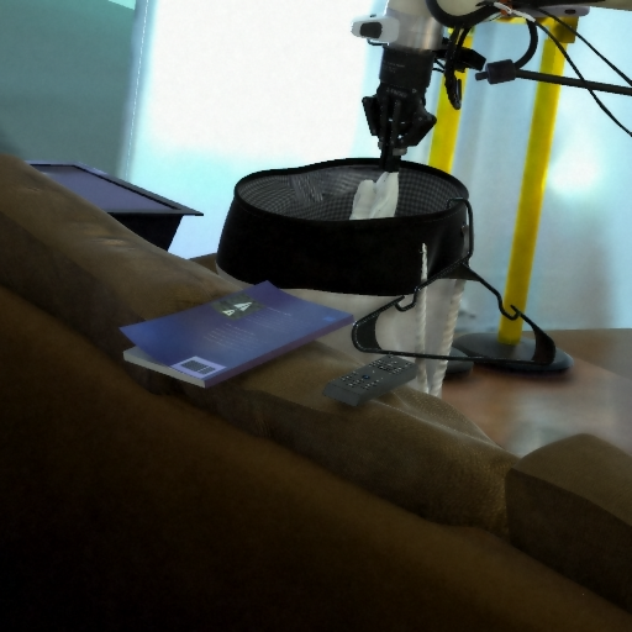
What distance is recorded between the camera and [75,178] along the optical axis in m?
3.740

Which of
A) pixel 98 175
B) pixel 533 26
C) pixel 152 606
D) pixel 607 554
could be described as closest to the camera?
pixel 607 554

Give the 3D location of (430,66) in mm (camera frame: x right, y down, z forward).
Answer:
(161, -351, 3208)

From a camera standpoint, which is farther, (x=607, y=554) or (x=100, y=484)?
(x=100, y=484)

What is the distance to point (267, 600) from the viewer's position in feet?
8.425

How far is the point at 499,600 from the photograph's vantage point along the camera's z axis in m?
2.250

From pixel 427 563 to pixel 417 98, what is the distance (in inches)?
40.69

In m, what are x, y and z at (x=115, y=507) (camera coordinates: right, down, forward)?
(-0.249, 0.238, 2.836)

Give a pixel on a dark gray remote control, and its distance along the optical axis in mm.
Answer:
(394, 373), 2573 mm

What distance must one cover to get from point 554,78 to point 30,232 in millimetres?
861

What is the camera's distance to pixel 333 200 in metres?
3.429

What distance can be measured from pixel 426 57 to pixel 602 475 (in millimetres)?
1091

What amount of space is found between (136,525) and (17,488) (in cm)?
30.5

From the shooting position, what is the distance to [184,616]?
271.2 centimetres

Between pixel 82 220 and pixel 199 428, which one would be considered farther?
pixel 82 220

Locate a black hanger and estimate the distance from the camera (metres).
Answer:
(364,328), 3.066 metres

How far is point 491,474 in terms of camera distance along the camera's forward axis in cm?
239.4

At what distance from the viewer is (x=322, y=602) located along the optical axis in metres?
2.480

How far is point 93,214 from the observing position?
308.8 centimetres
